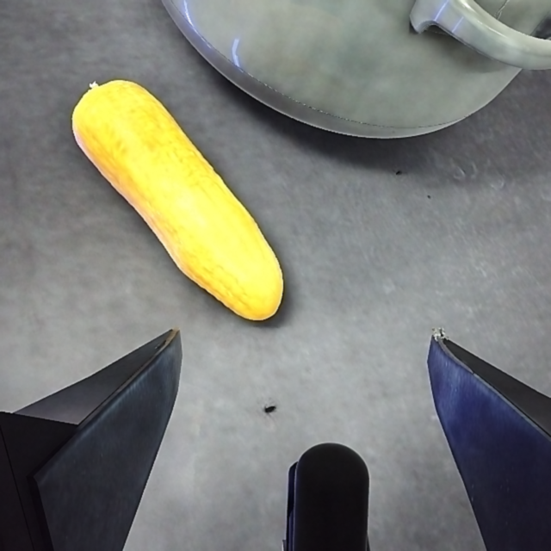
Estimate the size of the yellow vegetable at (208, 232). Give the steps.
Real size ~ 12.5 cm
Endpoints: (90, 89), (274, 312)
Size in the image = sqrt((274 - 90)**2 + (312 - 89)**2) = 289 px
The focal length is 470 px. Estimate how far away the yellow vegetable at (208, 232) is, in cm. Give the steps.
Distance = focal length * real size / size in the image = 470 * 12.5 / 289 = 20.3 cm
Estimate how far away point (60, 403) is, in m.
0.089
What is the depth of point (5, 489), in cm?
6.4
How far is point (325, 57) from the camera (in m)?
0.209
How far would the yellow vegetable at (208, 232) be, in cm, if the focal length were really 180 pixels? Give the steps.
Distance = focal length * real size / size in the image = 180 * 12.5 / 289 = 7.8 cm
